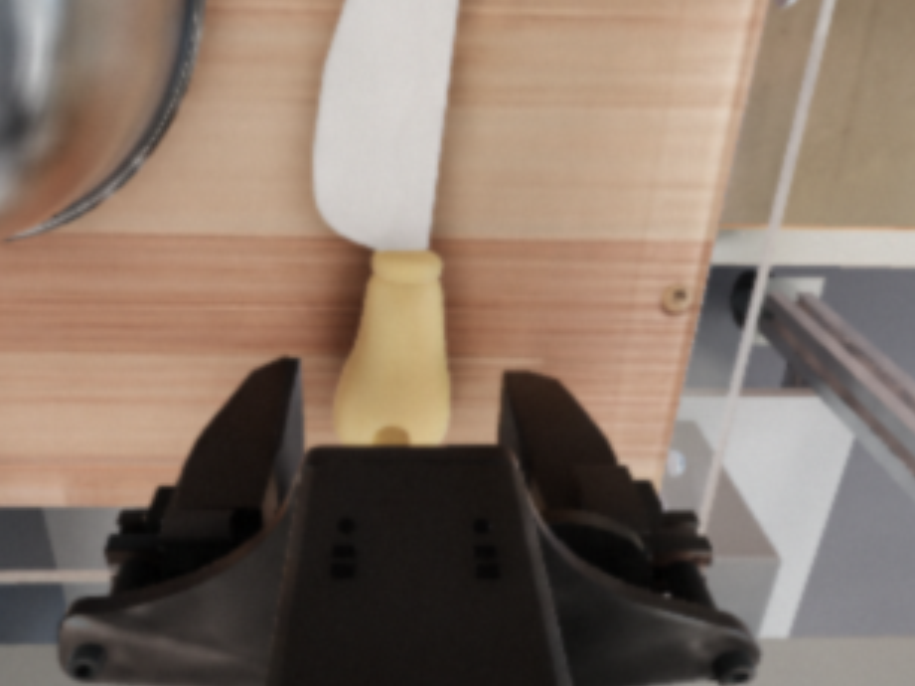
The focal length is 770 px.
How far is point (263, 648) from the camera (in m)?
0.110
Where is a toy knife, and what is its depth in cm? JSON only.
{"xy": [397, 25], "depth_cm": 14.9}
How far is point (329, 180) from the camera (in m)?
0.161
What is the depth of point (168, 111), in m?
0.158
